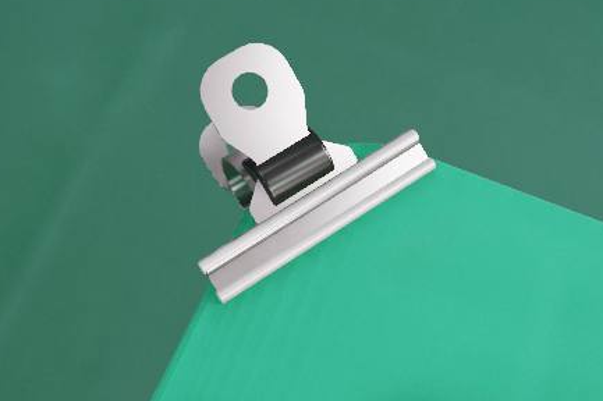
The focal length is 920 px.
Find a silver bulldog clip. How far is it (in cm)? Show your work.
Pixel: (276, 152)
Edge pixels: (218, 60), (330, 235)
Span in pixels = sqrt((330 - 218)^2 + (235 - 60)^2) = 208 px
Physical span ≈ 6.0 cm
Depth = focal length * physical span / span in pixels = 920 * 6.0 / 208 = 26.5 cm
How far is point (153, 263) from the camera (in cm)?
102.1
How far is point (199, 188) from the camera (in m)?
1.055
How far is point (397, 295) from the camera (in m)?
0.267
